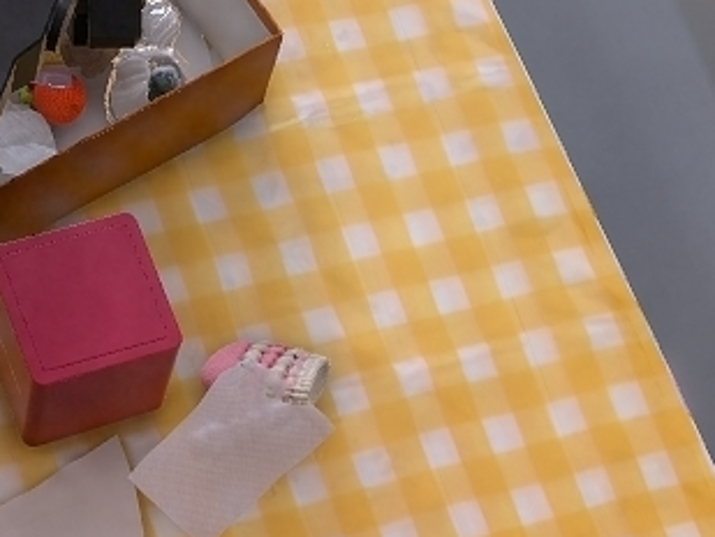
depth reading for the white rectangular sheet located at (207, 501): 2.03 m.
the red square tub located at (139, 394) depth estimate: 2.03 m.
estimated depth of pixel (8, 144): 2.08 m.
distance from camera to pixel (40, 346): 1.96 m.
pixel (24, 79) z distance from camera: 1.79 m.
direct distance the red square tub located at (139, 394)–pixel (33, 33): 0.36 m.
